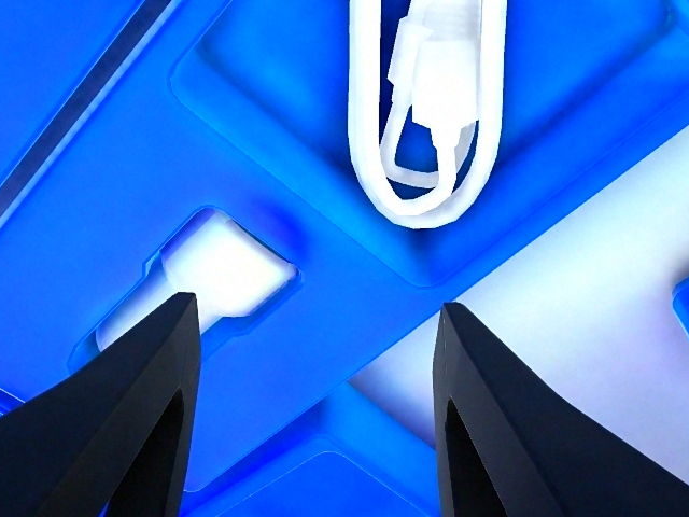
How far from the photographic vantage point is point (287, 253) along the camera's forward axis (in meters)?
0.152

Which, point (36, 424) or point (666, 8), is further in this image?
point (666, 8)

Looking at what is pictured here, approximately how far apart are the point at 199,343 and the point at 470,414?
1.81 inches

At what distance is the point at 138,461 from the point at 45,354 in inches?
3.11

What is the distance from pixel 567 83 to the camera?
153 mm

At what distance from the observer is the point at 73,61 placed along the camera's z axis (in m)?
0.129

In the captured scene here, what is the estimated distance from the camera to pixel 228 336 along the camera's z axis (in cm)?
16.6

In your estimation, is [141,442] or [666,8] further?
[666,8]

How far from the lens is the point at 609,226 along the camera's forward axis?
17.5cm

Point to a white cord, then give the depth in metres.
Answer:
(459,73), 0.141 metres

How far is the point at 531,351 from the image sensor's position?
198 mm

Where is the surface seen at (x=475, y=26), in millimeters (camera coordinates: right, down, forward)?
(24, -43, 140)

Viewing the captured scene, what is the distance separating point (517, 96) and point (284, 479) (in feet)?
0.438

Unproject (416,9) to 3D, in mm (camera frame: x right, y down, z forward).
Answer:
(13, -45, 138)

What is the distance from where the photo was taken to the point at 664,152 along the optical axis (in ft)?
0.539

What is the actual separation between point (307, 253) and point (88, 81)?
0.058 metres

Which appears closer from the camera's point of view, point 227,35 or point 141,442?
point 141,442

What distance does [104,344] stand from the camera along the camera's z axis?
17.2 centimetres
